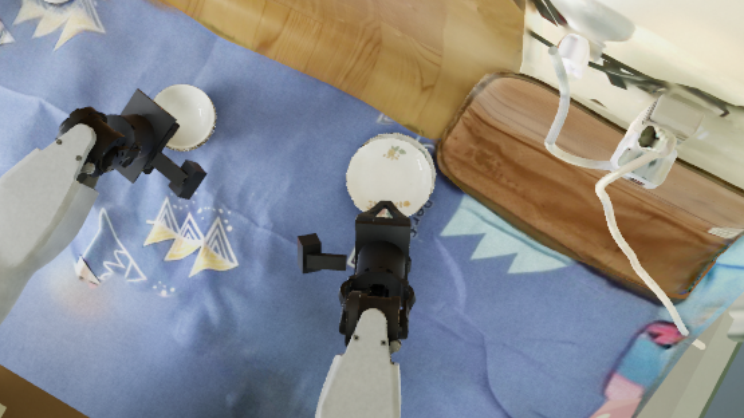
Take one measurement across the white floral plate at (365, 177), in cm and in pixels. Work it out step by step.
Actual size ~ 11.4 cm
Opposite edges: (347, 170), (432, 181)
Size in the image = sqrt((432 - 347)**2 + (181 - 170)**2) = 86 px
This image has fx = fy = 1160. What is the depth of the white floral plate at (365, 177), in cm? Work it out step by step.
Distance = focal length * actual size / size in the image = 1160 * 11.4 / 86 = 153.8 cm
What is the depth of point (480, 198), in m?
1.548
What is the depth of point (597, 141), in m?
1.341
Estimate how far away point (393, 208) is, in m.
1.461
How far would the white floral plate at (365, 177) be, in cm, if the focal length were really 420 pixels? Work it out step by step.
Distance = focal length * actual size / size in the image = 420 * 11.4 / 86 = 55.7 cm
